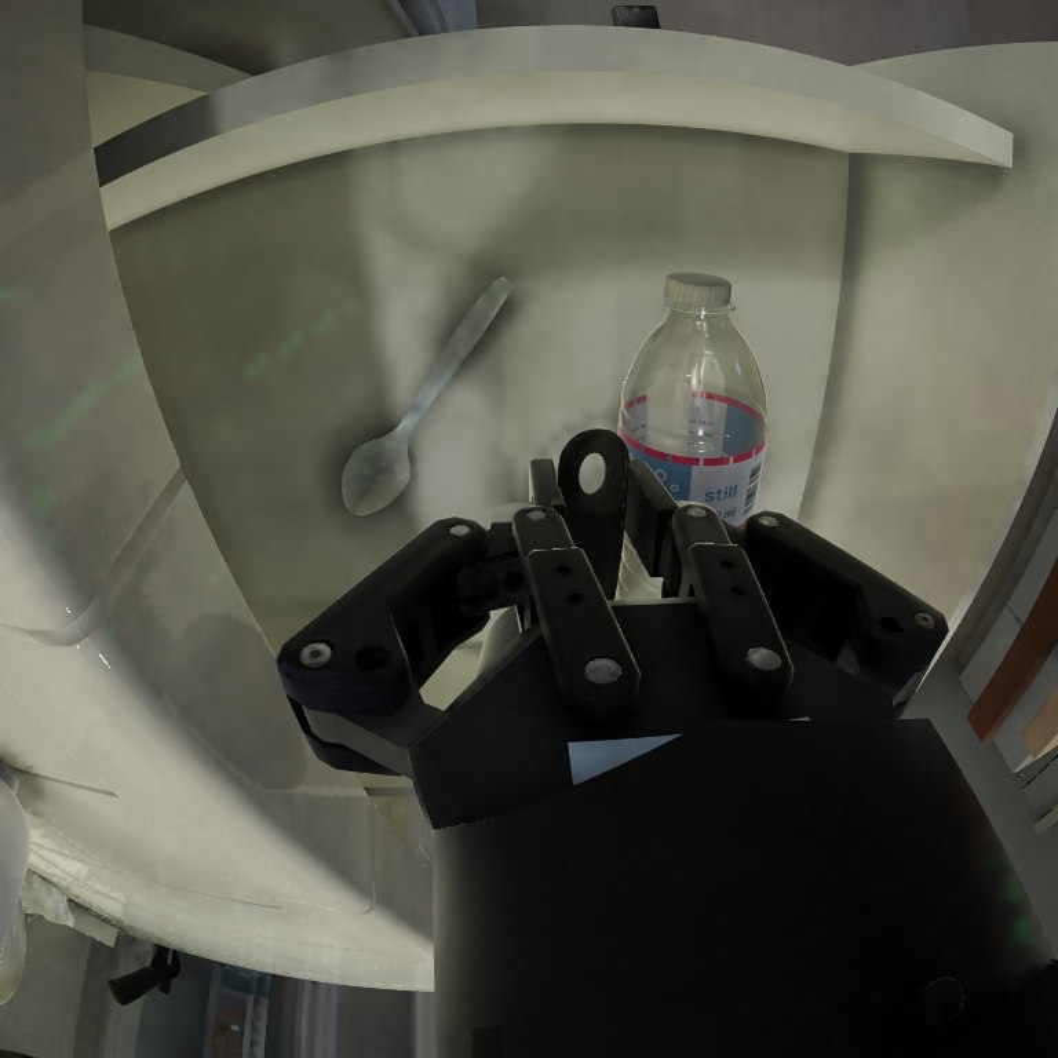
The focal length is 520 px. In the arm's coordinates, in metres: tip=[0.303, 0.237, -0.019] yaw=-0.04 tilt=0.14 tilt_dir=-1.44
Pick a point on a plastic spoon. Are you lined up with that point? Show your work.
Plastic spoon: at (375, 459)
Spot straight below the gripper: (559, 400)
Offset right in the picture ≈ -0.084 m
Offset up in the picture ≈ -0.021 m
Picture right, in the arm's axes = (cos(yaw), sin(yaw)) = (cos(-0.04), sin(-0.04)) = (0.999, -0.040)
Picture up, in the arm's axes = (-sin(yaw), cos(yaw)) = (0.040, 0.999)
Move = offset right × picture right + offset up × picture up = -0.084 × (0.999, -0.040) + (-0.021) × (0.040, 0.999) = (-0.085, -0.018) m
Target = tip + move = (0.303, 0.237) + (-0.085, -0.018) = (0.218, 0.219) m
Distance to move = √((-0.085)² + (-0.018)²) = 0.087 m
Lined up (within 0.02 m)? 0.087 ≥ 0.02, so no
